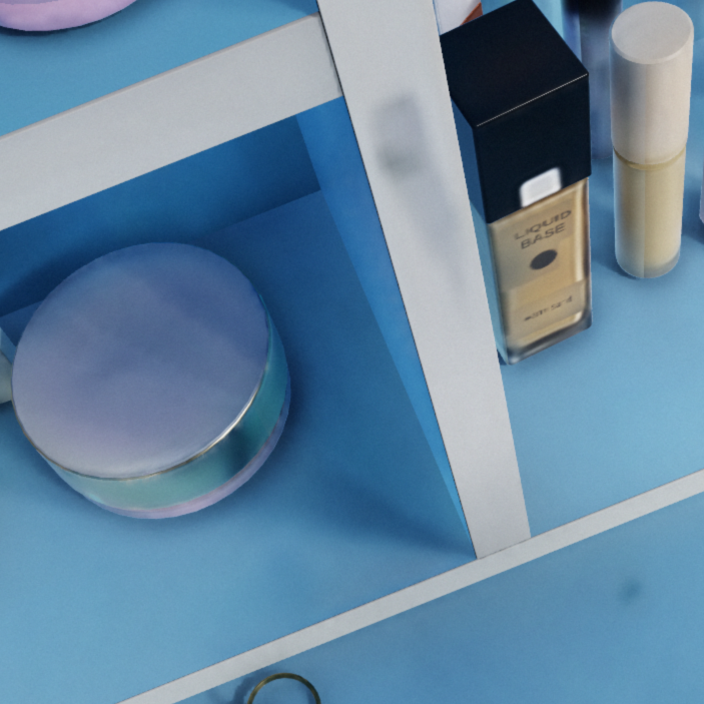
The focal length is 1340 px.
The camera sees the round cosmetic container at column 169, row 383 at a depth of 35.1 centimetres.
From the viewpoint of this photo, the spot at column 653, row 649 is 34.3 centimetres away.
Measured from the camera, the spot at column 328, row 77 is 18.6 centimetres away.
